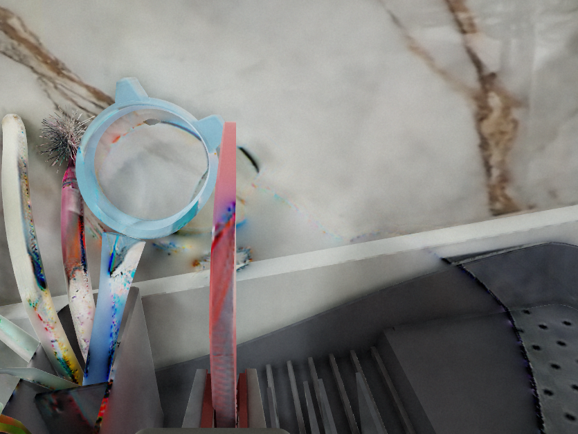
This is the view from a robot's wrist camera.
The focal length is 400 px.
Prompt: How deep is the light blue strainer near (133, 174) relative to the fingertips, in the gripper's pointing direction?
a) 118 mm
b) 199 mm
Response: b) 199 mm

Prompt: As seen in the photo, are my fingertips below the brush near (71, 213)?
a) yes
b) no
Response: a) yes

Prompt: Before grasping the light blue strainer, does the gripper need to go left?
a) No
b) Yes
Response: b) Yes

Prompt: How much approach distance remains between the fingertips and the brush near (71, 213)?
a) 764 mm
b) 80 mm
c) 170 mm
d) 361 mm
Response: c) 170 mm

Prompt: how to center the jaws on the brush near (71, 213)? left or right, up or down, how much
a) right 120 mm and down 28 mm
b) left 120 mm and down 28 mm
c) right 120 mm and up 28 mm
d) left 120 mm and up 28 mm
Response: d) left 120 mm and up 28 mm

